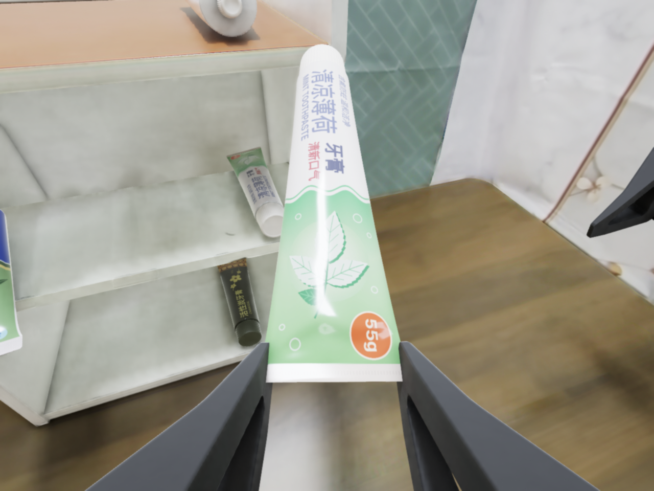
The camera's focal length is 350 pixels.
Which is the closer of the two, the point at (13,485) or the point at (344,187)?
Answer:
point at (344,187)
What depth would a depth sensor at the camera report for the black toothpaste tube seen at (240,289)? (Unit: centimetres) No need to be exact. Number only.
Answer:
44
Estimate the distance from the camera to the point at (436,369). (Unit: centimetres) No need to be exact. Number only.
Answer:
8
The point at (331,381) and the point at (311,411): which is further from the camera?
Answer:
point at (311,411)
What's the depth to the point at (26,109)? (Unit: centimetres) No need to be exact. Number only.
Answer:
39
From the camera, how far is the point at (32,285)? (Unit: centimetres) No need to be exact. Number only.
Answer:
27
